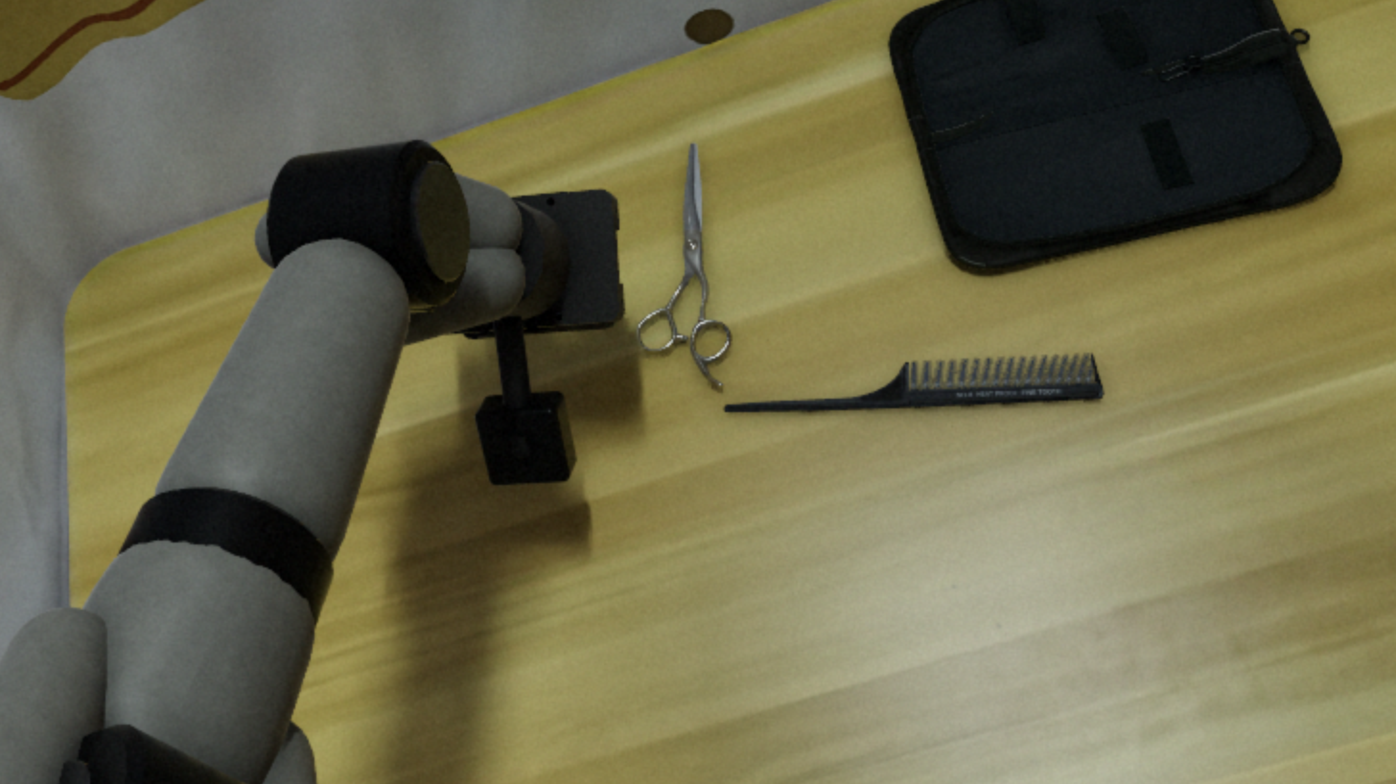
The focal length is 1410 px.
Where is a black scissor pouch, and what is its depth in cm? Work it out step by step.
Location: (1028, 131)
Endpoints: (916, 148), (1298, 53)
Apparent size = √((1298 − 916)² + (148 − 53)²) = 394 px
Actual size ≈ 21.4 cm
Depth = focal length × actual size / apparent size = 1410 × 21.4 / 394 = 76.6 cm
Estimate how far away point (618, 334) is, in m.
0.816
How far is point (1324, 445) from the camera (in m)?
0.697
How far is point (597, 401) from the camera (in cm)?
80.0
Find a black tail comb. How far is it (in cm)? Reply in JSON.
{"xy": [948, 397], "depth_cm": 74.8}
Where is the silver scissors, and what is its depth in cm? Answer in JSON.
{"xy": [695, 252], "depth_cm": 82.1}
